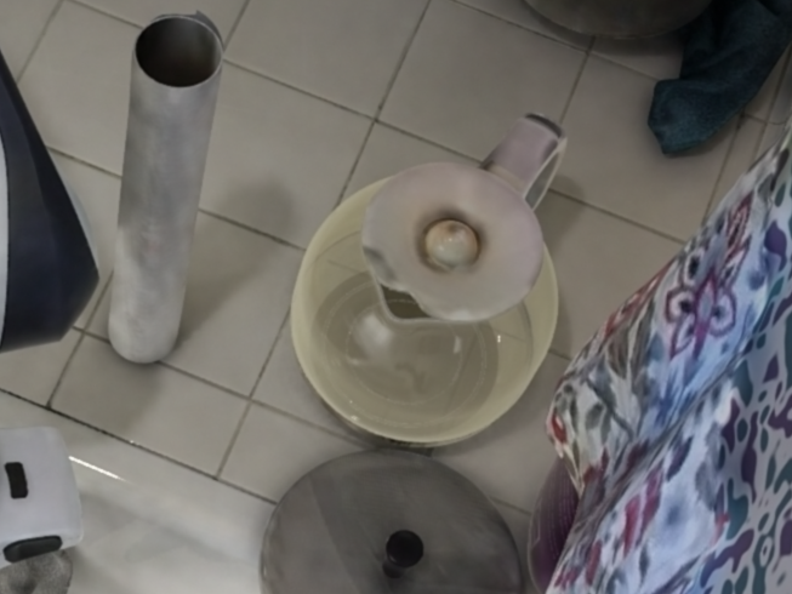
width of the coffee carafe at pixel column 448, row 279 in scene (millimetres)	146
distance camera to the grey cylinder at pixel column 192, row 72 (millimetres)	952
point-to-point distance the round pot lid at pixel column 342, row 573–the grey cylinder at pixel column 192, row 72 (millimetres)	306
